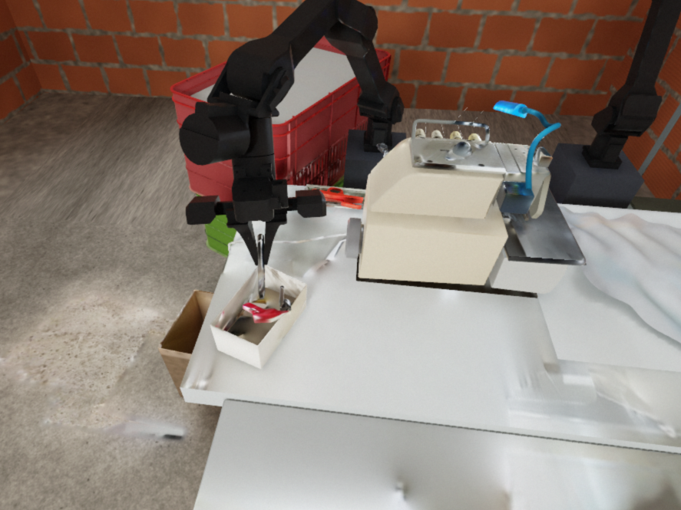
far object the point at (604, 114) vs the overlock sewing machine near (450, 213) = The point at (604, 114)
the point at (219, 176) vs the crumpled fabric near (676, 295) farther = The point at (219, 176)
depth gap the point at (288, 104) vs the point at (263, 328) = 48.8 centimetres
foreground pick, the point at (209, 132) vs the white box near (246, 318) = The point at (209, 132)
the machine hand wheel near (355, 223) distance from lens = 69.3 centimetres
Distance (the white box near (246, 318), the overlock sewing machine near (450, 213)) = 33.9 centimetres
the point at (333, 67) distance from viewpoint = 130.1 centimetres
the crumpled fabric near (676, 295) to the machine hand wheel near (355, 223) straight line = 51.3 centimetres
